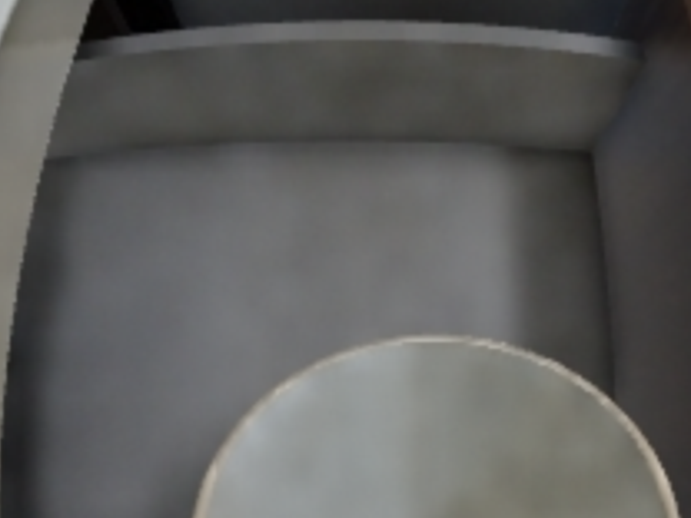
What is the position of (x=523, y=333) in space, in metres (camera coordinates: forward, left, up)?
(0.261, -0.078, -0.032)

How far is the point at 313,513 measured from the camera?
143 mm

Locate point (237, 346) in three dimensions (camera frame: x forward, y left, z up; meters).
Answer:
(0.267, 0.048, -0.038)

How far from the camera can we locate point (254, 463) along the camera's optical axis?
119 mm

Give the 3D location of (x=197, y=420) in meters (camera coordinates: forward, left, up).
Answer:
(0.257, 0.065, -0.068)

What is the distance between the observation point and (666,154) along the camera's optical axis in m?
0.205

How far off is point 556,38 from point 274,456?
19.1cm

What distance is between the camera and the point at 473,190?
287 mm

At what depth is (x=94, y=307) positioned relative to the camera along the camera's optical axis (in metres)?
0.279

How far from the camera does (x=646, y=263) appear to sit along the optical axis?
0.223 meters

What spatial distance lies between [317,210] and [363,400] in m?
0.163

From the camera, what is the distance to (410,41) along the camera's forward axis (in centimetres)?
22.7

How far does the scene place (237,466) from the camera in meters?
0.114

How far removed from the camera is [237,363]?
265 mm
